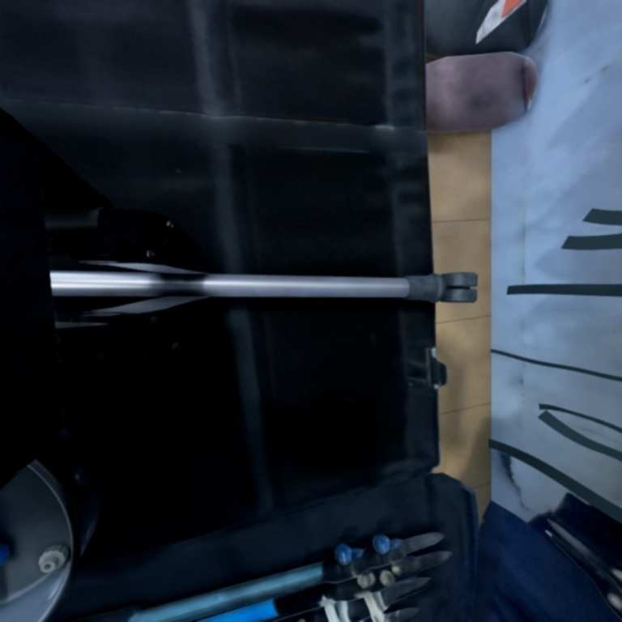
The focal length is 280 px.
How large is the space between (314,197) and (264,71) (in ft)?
0.28

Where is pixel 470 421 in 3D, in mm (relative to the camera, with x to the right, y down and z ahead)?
(543, 377, 944)

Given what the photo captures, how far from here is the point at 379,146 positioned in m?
0.21

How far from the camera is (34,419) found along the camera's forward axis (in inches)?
2.50

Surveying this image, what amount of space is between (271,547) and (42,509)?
24.6 centimetres

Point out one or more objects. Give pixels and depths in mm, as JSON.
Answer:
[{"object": "rounded mauve block", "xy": [463, 97], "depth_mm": 646}, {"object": "small nut", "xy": [51, 563], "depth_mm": 180}]

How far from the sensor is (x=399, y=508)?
1.201 ft

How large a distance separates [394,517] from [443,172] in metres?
0.86

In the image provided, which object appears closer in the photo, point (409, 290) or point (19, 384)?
point (19, 384)

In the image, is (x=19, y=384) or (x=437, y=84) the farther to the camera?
(x=437, y=84)

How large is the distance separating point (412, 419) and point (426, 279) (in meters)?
0.13

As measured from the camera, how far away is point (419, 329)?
237 millimetres

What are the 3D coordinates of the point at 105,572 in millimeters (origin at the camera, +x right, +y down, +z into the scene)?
(-213, 271, 287)

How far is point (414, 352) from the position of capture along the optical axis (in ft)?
0.78

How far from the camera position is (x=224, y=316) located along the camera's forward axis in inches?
7.81

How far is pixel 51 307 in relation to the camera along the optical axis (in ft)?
0.22

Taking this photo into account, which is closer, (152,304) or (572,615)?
(152,304)

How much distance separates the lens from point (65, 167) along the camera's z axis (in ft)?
0.28
